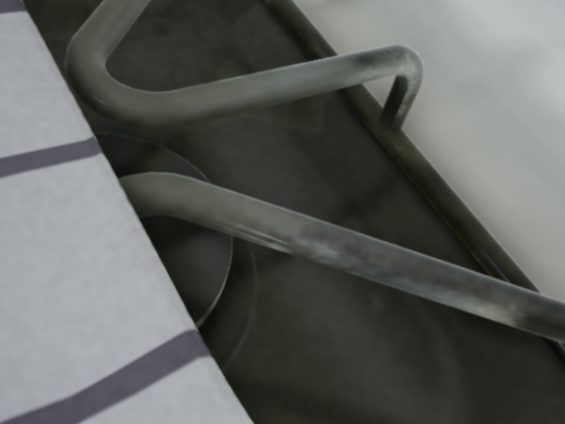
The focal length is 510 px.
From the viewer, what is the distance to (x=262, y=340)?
0.433 ft

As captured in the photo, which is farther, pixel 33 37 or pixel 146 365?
pixel 33 37

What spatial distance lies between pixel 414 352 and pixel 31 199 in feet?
0.338

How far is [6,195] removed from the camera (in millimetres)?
78

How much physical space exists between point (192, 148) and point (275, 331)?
6.5cm

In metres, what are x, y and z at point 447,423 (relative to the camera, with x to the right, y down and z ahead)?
(0.042, 0.053, 0.127)

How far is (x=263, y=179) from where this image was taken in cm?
16.2

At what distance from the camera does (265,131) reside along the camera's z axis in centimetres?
17.3

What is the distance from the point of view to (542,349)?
0.438 feet

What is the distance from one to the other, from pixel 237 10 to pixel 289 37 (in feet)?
0.084

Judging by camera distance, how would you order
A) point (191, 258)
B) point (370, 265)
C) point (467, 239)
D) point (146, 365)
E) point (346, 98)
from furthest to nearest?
1. point (346, 98)
2. point (467, 239)
3. point (191, 258)
4. point (370, 265)
5. point (146, 365)

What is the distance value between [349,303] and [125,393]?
86 millimetres

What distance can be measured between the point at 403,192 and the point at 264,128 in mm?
52

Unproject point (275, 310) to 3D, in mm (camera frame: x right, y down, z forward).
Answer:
(-2, 26, 137)

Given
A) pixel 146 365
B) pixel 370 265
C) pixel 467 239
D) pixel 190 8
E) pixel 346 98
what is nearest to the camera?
pixel 146 365

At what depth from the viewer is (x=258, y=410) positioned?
12.2cm

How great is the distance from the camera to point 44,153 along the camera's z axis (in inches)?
3.30

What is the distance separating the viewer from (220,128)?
17.0 cm

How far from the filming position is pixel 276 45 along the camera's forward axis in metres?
0.186

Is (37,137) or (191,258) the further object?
(191,258)

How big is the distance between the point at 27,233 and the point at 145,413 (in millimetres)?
31

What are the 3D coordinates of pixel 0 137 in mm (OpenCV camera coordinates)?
(-45, -12, 84)

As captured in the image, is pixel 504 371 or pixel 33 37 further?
pixel 504 371
